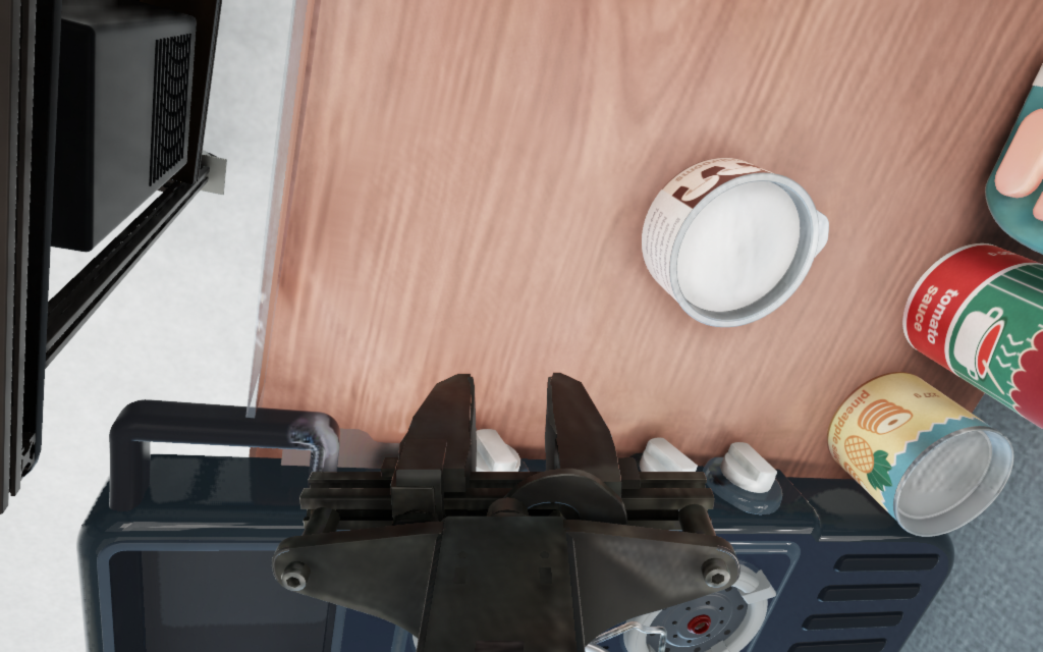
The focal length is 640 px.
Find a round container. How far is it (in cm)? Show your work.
Position in the image: (735, 218)
Edges: (672, 178), (790, 296)
Span in the image = sqrt((790 - 672)^2 + (296 - 178)^2) = 167 px
True span: about 7.2 cm
Distance from the camera = focal length * true span / span in the image = 640 * 7.2 / 167 = 27.6 cm
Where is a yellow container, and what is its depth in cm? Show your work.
Position in the image: (894, 437)
Edges: (871, 497), (962, 406)
Span in the image = sqrt((962 - 871)^2 + (497 - 406)^2) = 129 px
True span: about 6.4 cm
Distance from the camera = focal length * true span / span in the image = 640 * 6.4 / 129 = 31.8 cm
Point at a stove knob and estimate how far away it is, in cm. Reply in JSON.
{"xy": [751, 467], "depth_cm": 33.2}
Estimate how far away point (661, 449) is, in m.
0.325
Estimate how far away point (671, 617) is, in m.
0.335
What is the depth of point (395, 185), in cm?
25.3
